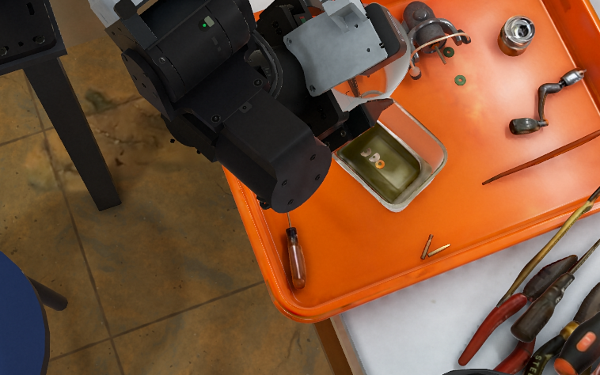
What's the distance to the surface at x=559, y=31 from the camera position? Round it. 98 cm
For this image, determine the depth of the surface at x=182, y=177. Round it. 169 cm
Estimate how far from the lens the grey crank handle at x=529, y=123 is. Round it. 93 cm
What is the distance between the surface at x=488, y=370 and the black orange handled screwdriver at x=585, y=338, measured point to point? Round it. 13 cm
